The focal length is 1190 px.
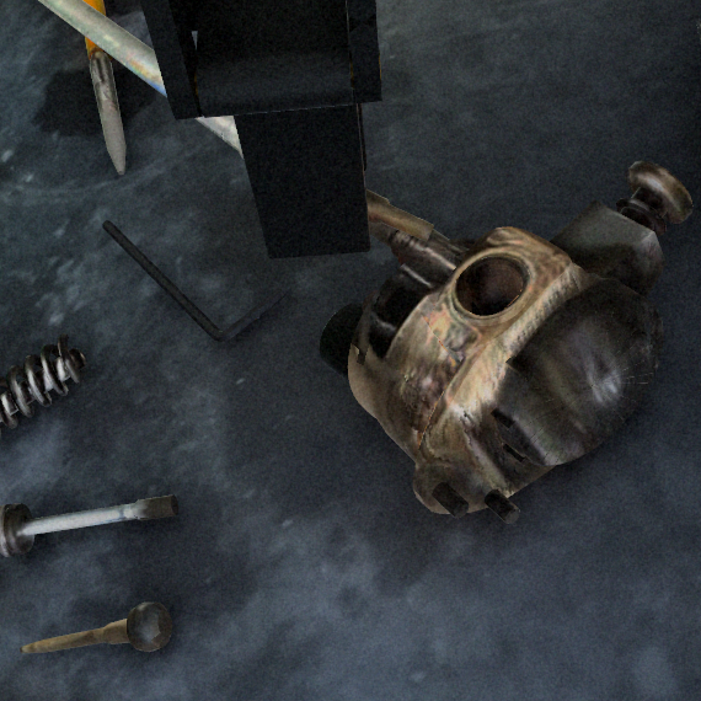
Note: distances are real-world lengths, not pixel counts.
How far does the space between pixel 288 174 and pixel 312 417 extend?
0.388ft

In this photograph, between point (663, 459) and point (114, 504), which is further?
point (114, 504)

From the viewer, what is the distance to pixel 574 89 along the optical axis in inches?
14.46

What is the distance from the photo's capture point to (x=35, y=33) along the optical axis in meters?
0.48

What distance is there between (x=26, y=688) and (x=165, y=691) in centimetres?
4.5

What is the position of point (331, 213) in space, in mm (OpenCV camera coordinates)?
(-4, -29, 252)

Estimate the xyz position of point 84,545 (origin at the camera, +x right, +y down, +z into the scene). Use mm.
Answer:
(-79, 57, 349)

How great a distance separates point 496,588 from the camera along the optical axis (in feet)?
0.99

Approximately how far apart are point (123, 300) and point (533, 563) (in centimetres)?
16.4

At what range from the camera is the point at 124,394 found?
1.217 feet

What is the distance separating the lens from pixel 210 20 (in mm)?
187

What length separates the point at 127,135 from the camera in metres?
0.43

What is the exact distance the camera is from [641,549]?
0.29 metres

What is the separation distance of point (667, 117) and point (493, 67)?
2.37 inches

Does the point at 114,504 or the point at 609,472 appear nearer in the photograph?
the point at 609,472

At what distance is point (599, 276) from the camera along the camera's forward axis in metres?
0.28

